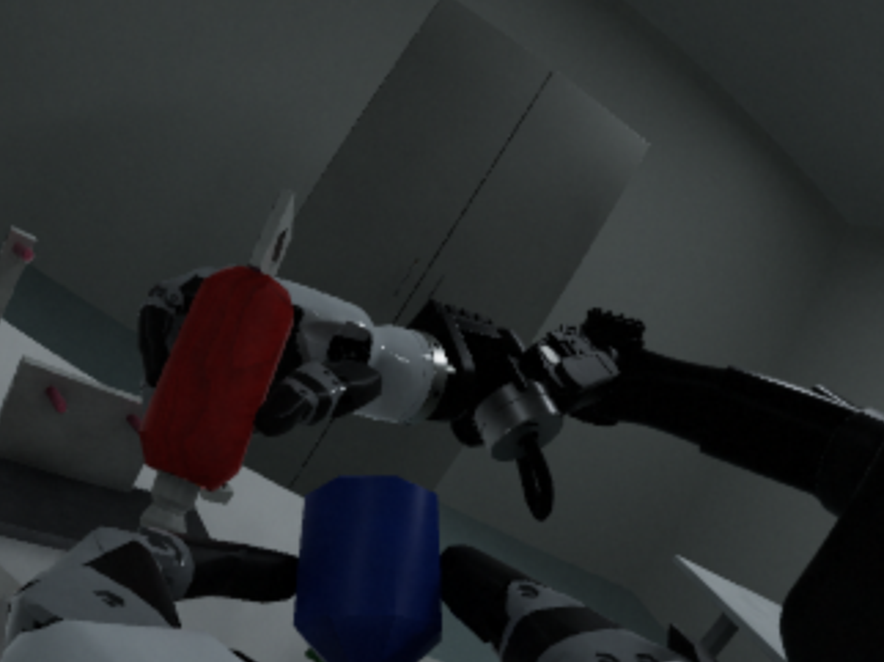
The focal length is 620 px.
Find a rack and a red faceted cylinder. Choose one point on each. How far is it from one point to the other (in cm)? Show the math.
Rack: pixel (61, 429), depth: about 42.8 cm
Red faceted cylinder: pixel (188, 416), depth: about 19.1 cm
Difference across the image: about 20.4 cm
Depth difference = 42.8 - 19.1 = 23.7 cm
Distance = sqrt(difference across the image^2 + depth difference^2) = sqrt(20.4^2 + 23.7^2) = 31.3 cm
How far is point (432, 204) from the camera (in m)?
1.980
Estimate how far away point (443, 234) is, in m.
2.001
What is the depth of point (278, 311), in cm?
21.7
